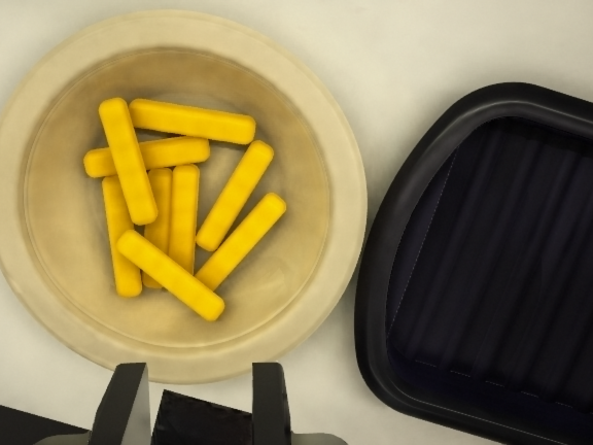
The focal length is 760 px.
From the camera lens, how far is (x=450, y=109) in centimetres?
31.1

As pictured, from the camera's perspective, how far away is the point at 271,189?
0.34 meters

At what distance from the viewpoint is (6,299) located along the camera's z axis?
0.36 meters

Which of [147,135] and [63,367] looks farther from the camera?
[63,367]

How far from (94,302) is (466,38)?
0.20m

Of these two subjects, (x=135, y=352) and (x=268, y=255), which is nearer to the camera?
(x=135, y=352)

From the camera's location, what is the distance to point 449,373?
1.199 feet

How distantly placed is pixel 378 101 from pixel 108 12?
124mm

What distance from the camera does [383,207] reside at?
321 mm

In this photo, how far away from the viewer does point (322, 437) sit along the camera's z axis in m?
0.15

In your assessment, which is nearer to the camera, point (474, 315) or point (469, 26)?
point (469, 26)

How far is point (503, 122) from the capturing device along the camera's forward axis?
0.34 meters

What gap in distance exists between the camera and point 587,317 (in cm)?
35.8

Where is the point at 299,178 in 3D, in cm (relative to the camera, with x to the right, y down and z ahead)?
(0.1, -2.0, 33.8)

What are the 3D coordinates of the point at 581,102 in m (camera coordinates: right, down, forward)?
(0.114, -0.048, 0.309)

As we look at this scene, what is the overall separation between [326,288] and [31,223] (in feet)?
0.42

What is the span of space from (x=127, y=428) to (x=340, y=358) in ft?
0.76
